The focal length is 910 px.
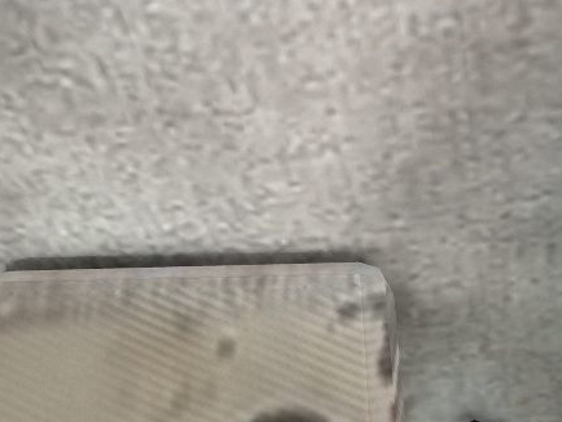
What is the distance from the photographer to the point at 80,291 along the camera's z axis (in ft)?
0.520

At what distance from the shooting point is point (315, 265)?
6.35 inches

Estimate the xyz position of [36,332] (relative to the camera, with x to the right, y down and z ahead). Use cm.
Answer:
(-4.1, 2.1, 15.3)

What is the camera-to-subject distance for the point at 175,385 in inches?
5.69

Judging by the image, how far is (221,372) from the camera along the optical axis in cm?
14.6

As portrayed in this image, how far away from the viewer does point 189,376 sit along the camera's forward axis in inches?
5.73

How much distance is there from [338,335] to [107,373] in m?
0.038

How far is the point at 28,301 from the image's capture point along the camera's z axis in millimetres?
158

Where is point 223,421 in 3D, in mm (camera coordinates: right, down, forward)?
(-9, 32, 140)

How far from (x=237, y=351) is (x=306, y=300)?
0.015m

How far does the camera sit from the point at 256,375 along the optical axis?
0.475 ft

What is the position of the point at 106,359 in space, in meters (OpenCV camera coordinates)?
(-0.029, 0.024, 0.149)

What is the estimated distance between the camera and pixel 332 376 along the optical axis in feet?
0.472

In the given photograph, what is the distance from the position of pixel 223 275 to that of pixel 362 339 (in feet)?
0.090

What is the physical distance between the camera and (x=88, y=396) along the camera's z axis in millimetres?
144
